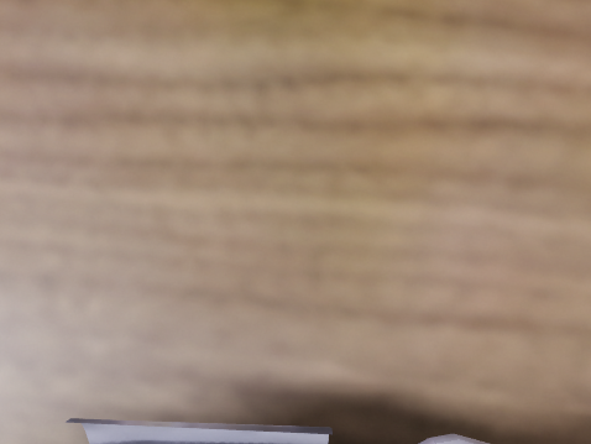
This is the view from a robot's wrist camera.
Input: How far into the scene is pixel (x=338, y=267), counting from the camera (millimetres)? Answer in JSON.
Output: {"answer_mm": 168}
Input: is the camera less than 85 mm away from pixel (x=242, y=422)
Answer in JSON.
Output: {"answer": false}
Input: Compute the depth of pixel (x=73, y=151) in camera coordinates. (Unit: millimetres) Answer in JSON.
Output: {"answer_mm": 167}
Input: What's the distance to pixel (x=539, y=371) from the camera position (millimetres)? Answer in JSON.
Output: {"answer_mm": 168}
Input: What's the straight distance from pixel (x=338, y=267) over to pixel (x=242, y=422) (millimetres)? Answer in JSON.
Output: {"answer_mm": 24}
Input: What's the length of the vector from pixel (x=187, y=156) to pixel (x=214, y=246) (millimetres)? Answer in JSON.
Output: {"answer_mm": 13}
